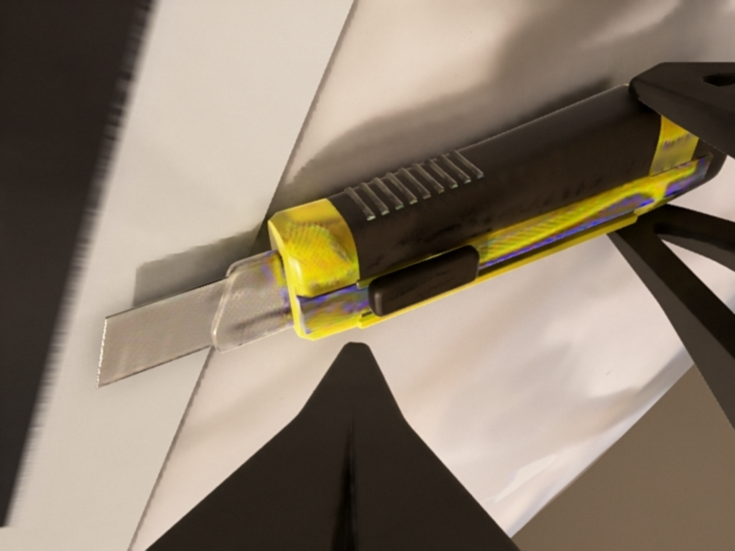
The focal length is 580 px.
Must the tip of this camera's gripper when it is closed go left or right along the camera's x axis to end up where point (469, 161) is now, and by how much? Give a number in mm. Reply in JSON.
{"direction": "right", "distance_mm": 26}

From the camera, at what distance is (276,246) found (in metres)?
0.127

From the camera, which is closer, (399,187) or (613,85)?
(399,187)

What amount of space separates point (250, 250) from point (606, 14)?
102 millimetres

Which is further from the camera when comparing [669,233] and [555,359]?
[555,359]

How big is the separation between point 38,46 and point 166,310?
0.053 m

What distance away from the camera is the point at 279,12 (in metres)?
0.101

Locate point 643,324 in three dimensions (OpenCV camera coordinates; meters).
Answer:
(0.121, 0.022, 0.257)

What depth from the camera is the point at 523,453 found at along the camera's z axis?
0.284 meters

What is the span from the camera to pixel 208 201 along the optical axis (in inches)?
4.62

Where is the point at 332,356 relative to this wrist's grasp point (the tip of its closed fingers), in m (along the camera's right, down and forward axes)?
(-0.008, 0.006, 0.054)

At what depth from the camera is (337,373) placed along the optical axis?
0.096 meters

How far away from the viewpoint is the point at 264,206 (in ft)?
0.407

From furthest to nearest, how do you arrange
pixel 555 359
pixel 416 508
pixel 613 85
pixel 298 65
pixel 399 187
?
pixel 555 359
pixel 613 85
pixel 399 187
pixel 298 65
pixel 416 508

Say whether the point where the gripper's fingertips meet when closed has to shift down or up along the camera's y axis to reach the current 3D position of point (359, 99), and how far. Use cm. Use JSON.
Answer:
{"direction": "up", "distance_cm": 5.6}

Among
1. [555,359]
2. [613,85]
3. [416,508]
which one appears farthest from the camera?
[555,359]

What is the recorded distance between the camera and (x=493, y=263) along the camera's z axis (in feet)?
0.474

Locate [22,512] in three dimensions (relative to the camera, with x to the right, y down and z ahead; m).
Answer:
(-0.087, 0.059, 0.147)

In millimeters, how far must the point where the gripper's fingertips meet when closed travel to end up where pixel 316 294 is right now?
18

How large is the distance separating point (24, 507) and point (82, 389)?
0.135ft

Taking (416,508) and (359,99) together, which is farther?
(359,99)

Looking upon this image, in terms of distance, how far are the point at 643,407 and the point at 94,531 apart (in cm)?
27.8

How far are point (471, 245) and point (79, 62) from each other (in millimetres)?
86

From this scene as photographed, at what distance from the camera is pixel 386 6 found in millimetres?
114

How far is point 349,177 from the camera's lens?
0.445ft

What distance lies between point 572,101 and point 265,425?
0.417 ft

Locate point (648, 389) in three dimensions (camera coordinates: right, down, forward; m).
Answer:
(0.148, 0.060, 0.308)
